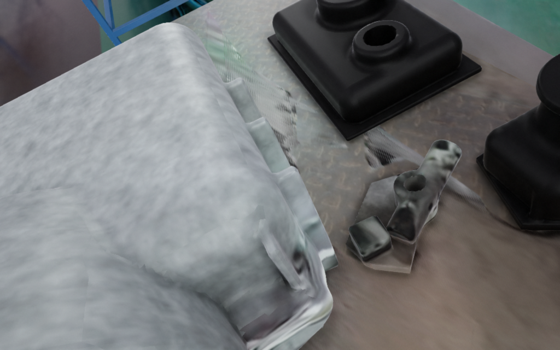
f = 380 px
<question>the surface at (539,313) or the surface at (479,75) nearer to camera
Reply in plain English.</question>
<answer>The surface at (539,313), it seems.</answer>
<question>What's the camera's distance to the metal bracket at (380,239)? Measure in inches. Reply in plain English.</question>
<answer>That's 16.7 inches.</answer>
<question>Let me know the depth of the surface at (279,73). Measure in inches. Reply in plain English.</question>
<answer>Its depth is about 29.5 inches.</answer>
<question>From this vantage point, how far off is the surface at (173,113)? Measure in inches. Reply in plain English.</question>
<answer>Roughly 14.3 inches from the viewpoint.</answer>
<question>depth of the surface at (91,164)
Measure in inches. Reply in plain English.</question>
<answer>About 14.0 inches.</answer>
